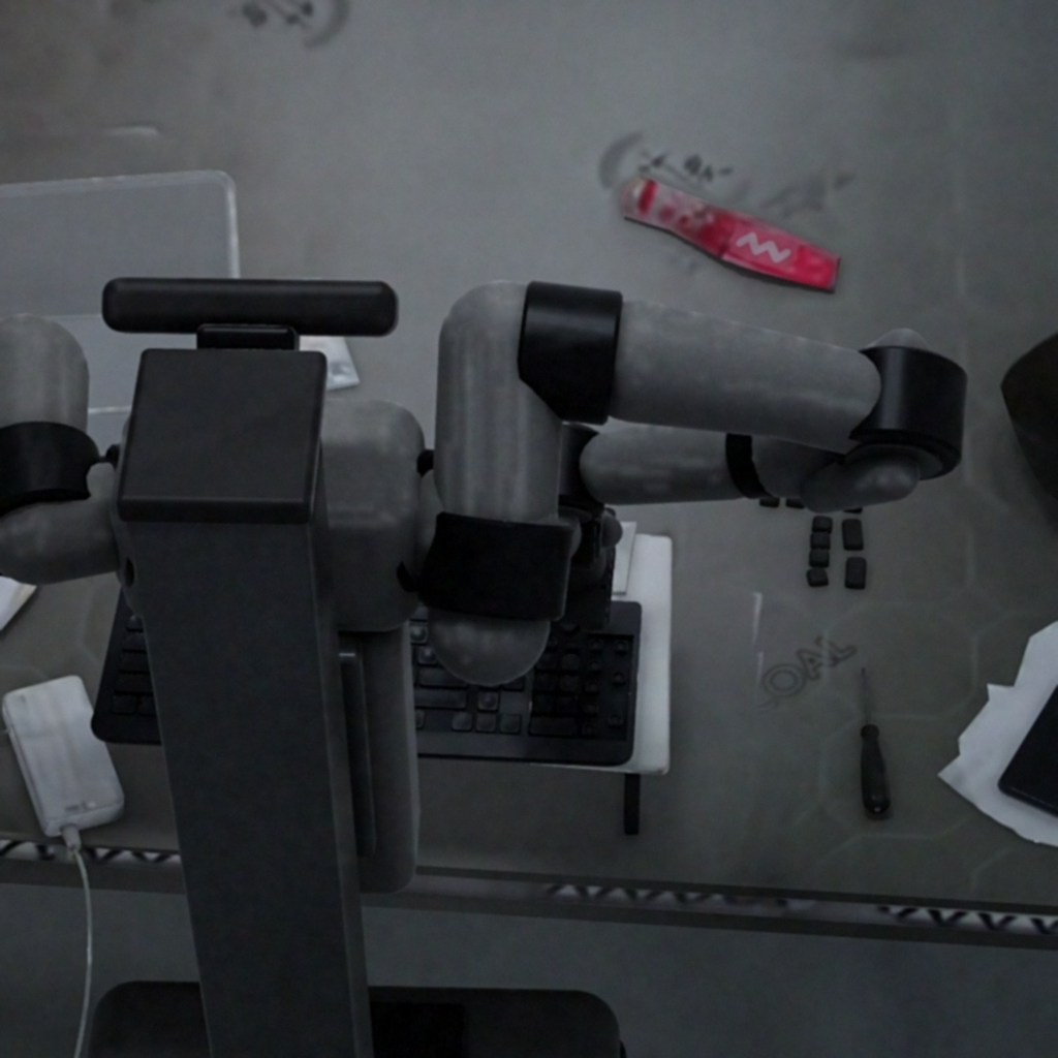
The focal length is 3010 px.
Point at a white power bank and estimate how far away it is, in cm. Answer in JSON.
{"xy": [60, 709], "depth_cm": 253.0}
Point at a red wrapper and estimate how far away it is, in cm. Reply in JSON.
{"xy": [792, 257], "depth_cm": 291.4}
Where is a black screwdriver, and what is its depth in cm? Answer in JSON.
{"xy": [871, 773], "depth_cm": 247.9}
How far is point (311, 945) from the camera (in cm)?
199.4
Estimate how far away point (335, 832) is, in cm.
191.0
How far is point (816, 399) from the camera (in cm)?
192.3
